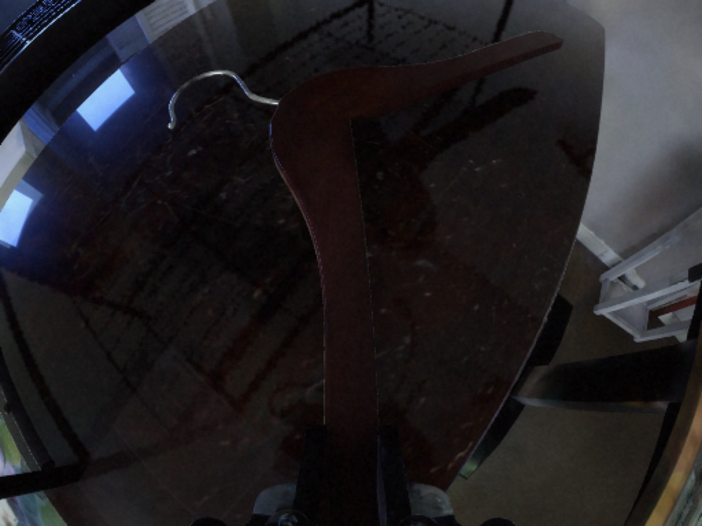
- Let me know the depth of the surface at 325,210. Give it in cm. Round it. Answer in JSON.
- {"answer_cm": 13}
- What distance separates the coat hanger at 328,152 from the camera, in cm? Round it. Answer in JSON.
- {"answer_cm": 14}
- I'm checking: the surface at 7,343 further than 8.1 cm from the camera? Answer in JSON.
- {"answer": true}
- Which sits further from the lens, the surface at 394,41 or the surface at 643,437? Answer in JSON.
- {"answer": "surface at 643,437"}
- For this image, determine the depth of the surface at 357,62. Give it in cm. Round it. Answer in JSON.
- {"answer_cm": 22}
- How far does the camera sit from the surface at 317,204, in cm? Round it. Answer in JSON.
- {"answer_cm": 13}
